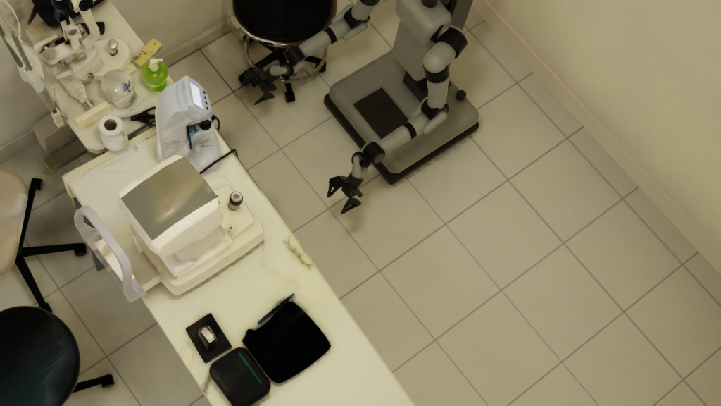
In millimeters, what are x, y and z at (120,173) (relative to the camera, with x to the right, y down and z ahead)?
(-774, -96, 3305)

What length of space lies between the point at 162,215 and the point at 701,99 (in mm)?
2130

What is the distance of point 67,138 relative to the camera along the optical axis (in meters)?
4.170

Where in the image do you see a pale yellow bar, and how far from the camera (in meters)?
(101, 106), 3.337 meters

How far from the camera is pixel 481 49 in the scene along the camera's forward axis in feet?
15.227

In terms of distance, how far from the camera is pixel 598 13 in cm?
403.9

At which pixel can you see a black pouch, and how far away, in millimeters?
(279, 357), 3086 millimeters

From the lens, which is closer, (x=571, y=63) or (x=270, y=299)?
(x=270, y=299)

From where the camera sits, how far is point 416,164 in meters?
4.257

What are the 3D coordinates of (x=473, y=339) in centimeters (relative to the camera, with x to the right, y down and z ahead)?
(44.8, 54.1, 407.2)

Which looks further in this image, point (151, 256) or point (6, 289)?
point (6, 289)

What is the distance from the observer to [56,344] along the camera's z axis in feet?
10.791

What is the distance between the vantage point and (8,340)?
327.9cm

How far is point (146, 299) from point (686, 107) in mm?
2154

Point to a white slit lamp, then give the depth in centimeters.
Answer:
[74, 72], 330.1 centimeters

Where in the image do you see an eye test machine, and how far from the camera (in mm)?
[208, 218], 2820 mm

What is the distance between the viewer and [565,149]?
4477 millimetres

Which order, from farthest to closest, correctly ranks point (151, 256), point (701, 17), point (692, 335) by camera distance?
point (692, 335)
point (701, 17)
point (151, 256)

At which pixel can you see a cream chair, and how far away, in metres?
[20, 211], 3.628 metres

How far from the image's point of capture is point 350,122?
4257 mm

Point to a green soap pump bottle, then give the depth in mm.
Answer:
(160, 82), 3367 mm

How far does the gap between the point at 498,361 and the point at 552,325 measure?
28.1cm

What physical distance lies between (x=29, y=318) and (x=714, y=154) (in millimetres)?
2565
